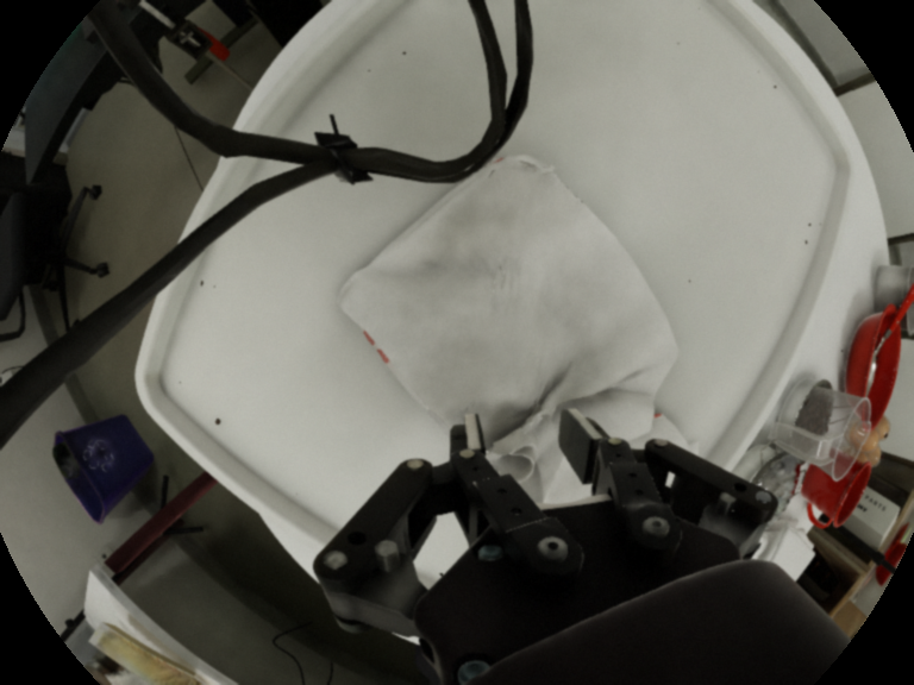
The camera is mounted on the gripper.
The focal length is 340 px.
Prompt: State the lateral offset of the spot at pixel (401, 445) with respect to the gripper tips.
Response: Left by 6.7 cm.

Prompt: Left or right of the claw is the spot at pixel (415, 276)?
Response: Left.

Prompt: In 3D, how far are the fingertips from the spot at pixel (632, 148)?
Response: ~20.1 cm.

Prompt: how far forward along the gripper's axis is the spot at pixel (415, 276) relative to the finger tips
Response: ~3.8 cm.

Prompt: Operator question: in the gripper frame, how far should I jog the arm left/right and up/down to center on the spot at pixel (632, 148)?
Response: Right by 9.2 cm, up by 17.0 cm.

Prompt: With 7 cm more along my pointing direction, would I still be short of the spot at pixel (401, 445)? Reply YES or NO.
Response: NO.

